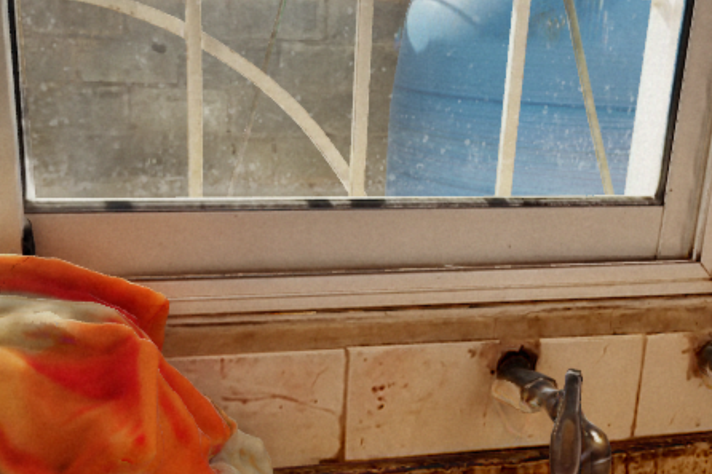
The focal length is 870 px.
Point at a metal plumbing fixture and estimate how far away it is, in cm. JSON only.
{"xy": [530, 391], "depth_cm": 67.2}
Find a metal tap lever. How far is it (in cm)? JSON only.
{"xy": [562, 455], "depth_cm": 60.5}
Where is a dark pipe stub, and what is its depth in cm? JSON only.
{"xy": [709, 361], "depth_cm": 74.6}
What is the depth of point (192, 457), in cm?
53.7
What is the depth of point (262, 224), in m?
0.673
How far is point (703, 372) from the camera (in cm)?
76.0
